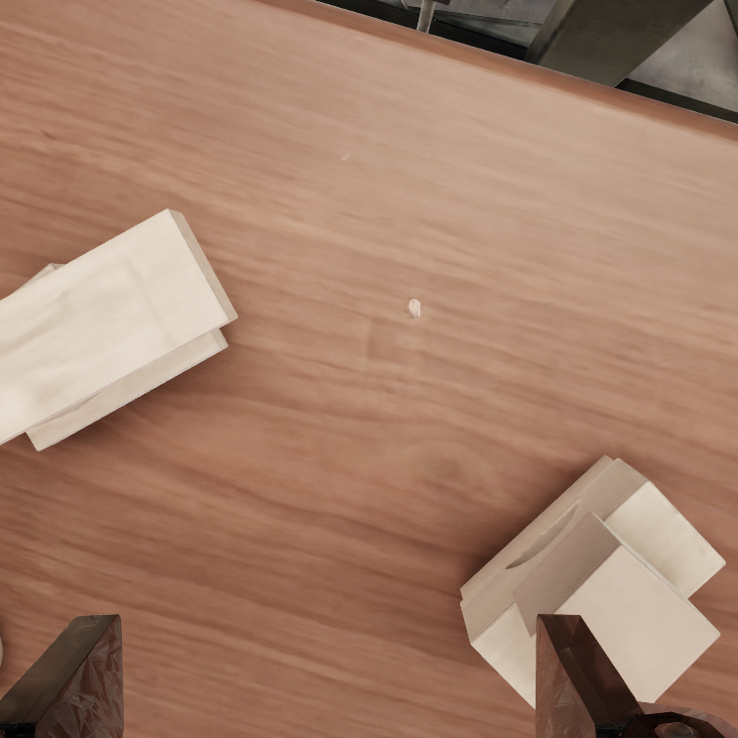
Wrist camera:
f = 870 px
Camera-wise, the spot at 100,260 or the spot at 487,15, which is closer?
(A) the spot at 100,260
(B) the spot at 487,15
A
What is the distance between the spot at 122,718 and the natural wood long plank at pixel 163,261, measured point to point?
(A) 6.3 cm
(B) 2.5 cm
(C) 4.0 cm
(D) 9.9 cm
D
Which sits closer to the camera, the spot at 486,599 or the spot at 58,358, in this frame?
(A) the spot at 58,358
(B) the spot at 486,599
A
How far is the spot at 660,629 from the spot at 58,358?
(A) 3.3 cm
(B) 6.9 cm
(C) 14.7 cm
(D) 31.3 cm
C
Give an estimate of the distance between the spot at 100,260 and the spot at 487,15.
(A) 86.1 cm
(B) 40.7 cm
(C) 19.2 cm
A
